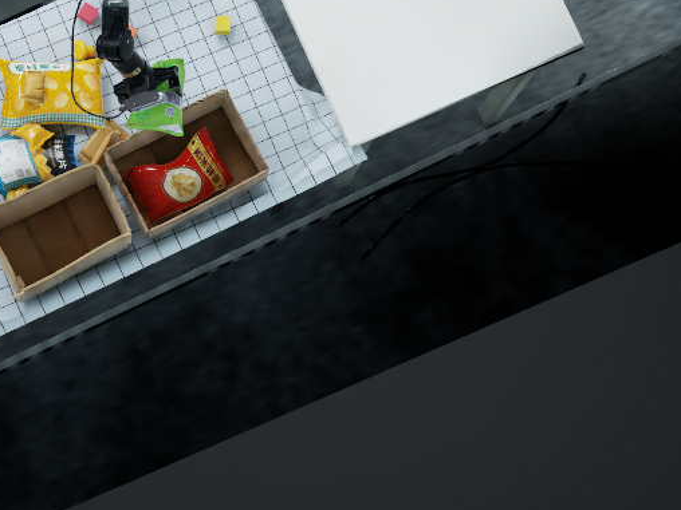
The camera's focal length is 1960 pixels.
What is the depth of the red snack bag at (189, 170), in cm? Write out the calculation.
True size ≈ 20.4 cm
Edges: (138, 197), (218, 155)
Size in pixels = √((218 - 138)² + (197 - 155)²) = 90 px
Distance = focal length × true size / size in pixels = 1960 × 20.4 / 90 = 444.3 cm
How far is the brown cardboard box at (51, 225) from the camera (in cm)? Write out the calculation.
True size ≈ 21.3 cm
Edges: (32, 187), (75, 274)
Size in pixels = √((75 - 32)² + (274 - 187)²) = 97 px
Distance = focal length × true size / size in pixels = 1960 × 21.3 / 97 = 430.4 cm
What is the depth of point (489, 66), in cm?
451.3
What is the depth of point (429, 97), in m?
4.487
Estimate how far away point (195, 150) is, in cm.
438.5
